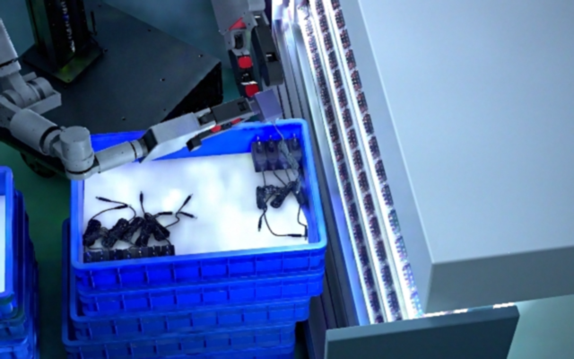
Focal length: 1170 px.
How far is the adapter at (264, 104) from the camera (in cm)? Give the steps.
Real size ≈ 8.6 cm
Edges: (259, 92), (273, 125)
Size in pixels = sqrt((273 - 259)^2 + (125 - 92)^2) = 36 px
Depth = focal length * real size / size in pixels = 1170 * 8.6 / 36 = 279.5 cm
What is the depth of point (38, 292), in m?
3.484
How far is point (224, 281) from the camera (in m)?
2.974
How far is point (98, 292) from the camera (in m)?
2.950
